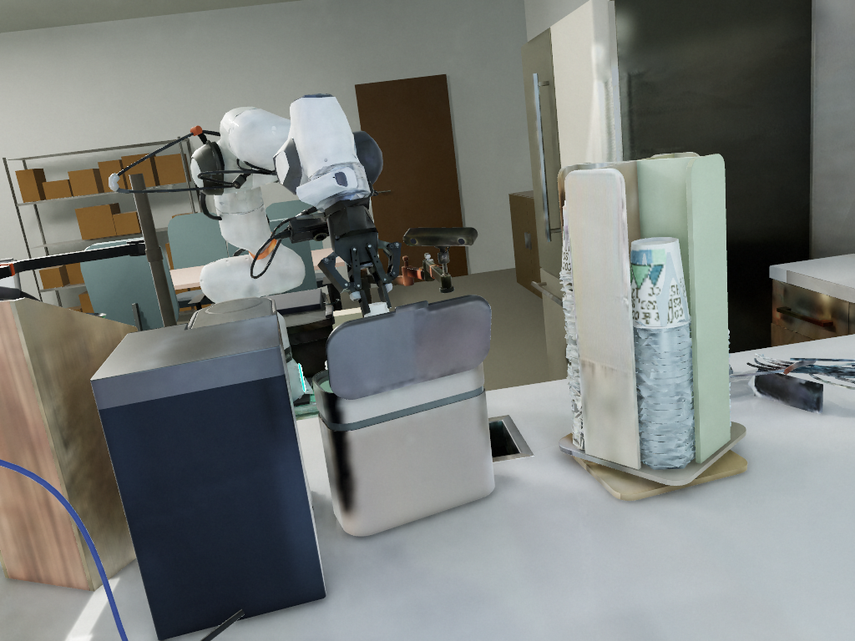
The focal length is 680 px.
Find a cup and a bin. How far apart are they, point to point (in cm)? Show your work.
Cup: at (644, 311), depth ≈ 91.9 cm
Bin: at (412, 427), depth ≈ 94.9 cm
Gap across the image ≈ 35.5 cm
Depth gap = 94.9 - 91.9 = 3.0 cm
Straight-line distance = √(gap across the image² + depth gap²) = √(35.5² + 3.0²) = 35.6 cm
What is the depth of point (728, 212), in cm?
226.1
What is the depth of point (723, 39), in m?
2.131
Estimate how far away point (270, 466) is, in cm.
77.9
